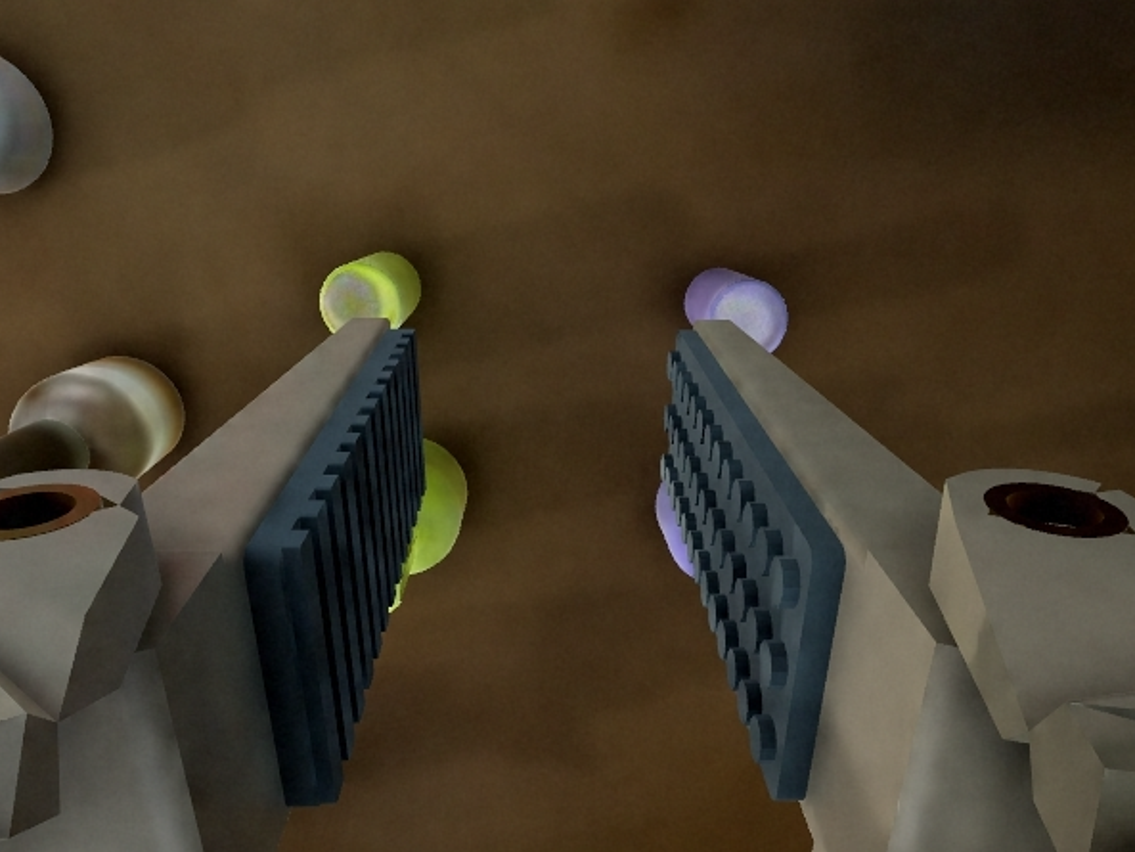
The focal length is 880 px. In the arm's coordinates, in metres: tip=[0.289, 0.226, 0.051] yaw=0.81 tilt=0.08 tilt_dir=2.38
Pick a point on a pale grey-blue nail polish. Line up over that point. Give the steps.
Pale grey-blue nail polish: pixel (10, 133)
Where the gripper would land: (539, 287)
Gap right in the picture ≈ -0.112 m
Gap up in the picture ≈ 0.033 m
Picture right, in the arm's axes = (cos(yaw), sin(yaw)) = (cos(0.81), sin(0.81)) = (0.689, 0.724)
Picture up, in the arm's axes = (-sin(yaw), cos(yaw)) = (-0.724, 0.689)
Move = gap right · picture right + gap up · picture up = -0.112 · (0.689, 0.724) + 0.033 · (-0.724, 0.689) = (-0.101, -0.058) m
New position = tip + move = (0.289, 0.226) + (-0.101, -0.058) = (0.188, 0.168) m
Length of the move = √((-0.101)² + (-0.058)²) = 0.116 m
Lined up to begin with (within 0.02 m)? 0.116 ≥ 0.02, so no
